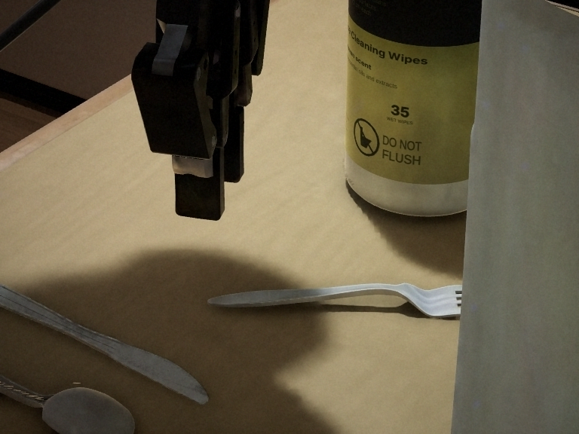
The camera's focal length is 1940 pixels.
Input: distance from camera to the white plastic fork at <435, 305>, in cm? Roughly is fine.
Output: 96
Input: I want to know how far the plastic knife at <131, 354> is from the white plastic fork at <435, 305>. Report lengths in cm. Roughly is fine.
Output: 15
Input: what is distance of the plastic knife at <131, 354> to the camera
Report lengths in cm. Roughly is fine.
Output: 92
